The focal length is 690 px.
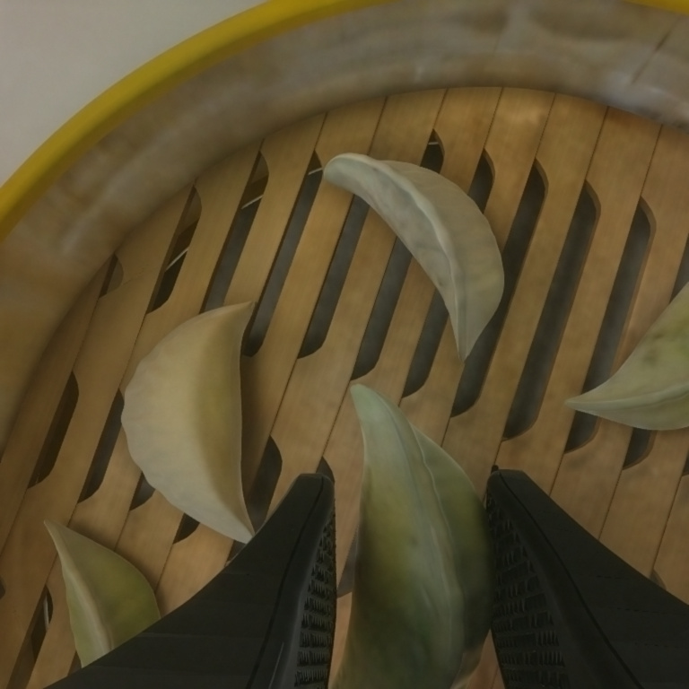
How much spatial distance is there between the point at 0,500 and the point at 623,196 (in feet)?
0.58

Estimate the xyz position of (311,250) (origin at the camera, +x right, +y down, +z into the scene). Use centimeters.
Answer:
(-0.8, -2.4, 17.9)

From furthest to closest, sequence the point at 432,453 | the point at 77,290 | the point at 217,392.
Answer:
the point at 77,290, the point at 217,392, the point at 432,453

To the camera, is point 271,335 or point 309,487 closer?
point 309,487

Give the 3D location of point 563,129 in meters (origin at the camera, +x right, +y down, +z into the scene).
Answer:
(0.057, -0.056, 0.179)

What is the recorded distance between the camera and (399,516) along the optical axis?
0.10 meters

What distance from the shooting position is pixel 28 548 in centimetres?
17.4

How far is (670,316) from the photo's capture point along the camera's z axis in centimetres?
16.4

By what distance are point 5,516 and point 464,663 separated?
127 millimetres

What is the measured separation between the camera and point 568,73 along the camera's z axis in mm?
170

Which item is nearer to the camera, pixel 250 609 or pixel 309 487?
pixel 250 609

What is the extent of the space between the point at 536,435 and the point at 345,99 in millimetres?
98

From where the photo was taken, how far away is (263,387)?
17.5 cm

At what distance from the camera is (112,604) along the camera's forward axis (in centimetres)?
15.7

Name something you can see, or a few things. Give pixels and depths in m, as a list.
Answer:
- green dumpling (432, 614): 0.096 m
- white dumpling (416, 203): 0.150 m

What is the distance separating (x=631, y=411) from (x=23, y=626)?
0.507 ft

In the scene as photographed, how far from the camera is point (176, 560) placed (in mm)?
171

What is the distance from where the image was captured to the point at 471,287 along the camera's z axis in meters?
0.16
